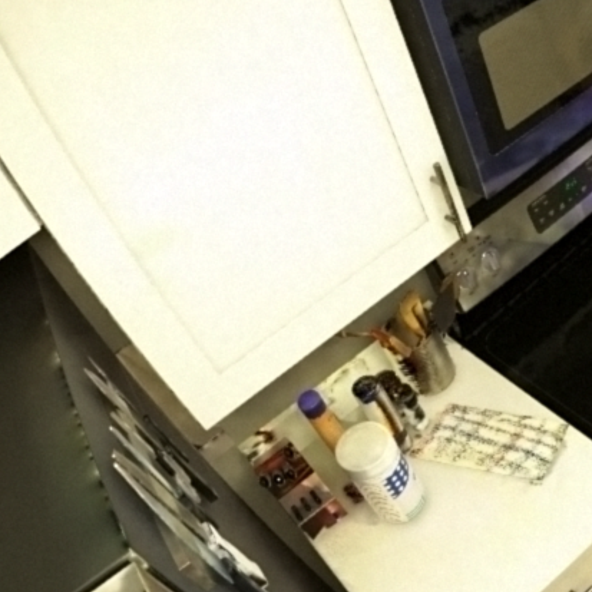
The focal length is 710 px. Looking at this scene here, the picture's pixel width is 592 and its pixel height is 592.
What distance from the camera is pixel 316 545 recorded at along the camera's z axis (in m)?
1.385

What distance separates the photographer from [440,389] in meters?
1.521

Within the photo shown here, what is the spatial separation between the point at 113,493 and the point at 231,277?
0.409 meters

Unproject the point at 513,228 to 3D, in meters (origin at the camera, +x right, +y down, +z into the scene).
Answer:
(0.469, -0.144, 1.476)

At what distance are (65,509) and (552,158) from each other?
1286 mm

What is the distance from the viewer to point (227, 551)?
80.0cm

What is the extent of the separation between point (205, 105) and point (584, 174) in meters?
1.009

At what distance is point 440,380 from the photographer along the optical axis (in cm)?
150.8

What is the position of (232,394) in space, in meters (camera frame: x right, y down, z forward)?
(-0.095, 0.146, 1.050)

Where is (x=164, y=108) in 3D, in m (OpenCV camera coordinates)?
(-0.164, -0.222, 0.831)

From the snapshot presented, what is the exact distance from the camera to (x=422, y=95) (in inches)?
38.37

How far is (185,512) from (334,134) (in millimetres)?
525

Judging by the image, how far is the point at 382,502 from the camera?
1.277m

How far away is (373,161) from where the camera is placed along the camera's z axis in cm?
99.4

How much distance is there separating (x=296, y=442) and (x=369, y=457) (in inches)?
14.62

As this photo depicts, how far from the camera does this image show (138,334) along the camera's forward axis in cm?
93.9

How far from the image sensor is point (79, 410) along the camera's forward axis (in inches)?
28.73
